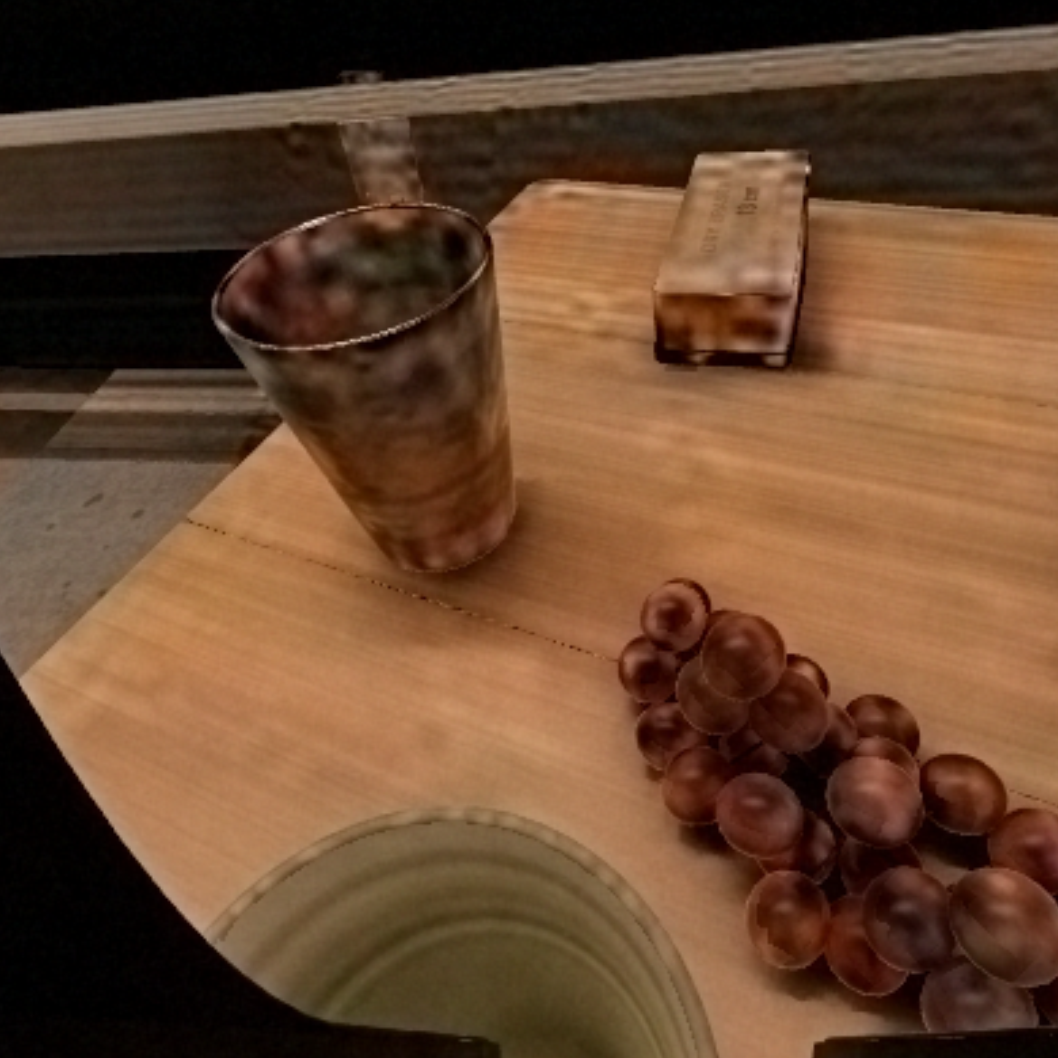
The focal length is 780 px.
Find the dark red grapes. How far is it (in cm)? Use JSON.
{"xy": [874, 926], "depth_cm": 14.6}
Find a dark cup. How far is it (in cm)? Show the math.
Pixel: (421, 302)
Endpoints: (310, 220), (515, 506)
Apparent size = sqrt((515 - 310)^2 + (506 - 220)^2) = 352 px
Real size: about 10.6 cm
Distance from the camera = focal length * real size / apparent size = 780 * 10.6 / 352 = 23.5 cm
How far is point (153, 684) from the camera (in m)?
0.24
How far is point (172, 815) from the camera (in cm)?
21.2
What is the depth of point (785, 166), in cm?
36.0
